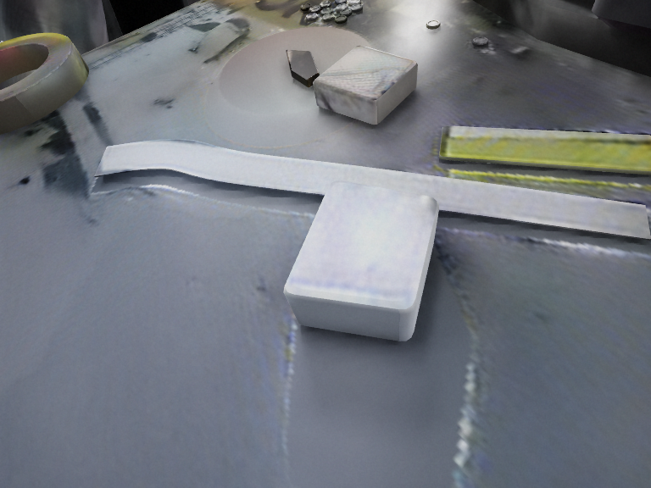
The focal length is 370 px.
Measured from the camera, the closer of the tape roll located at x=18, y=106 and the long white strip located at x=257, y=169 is the long white strip.
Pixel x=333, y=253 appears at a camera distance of 136 millimeters.
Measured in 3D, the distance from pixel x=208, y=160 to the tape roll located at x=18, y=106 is 170 millimeters.
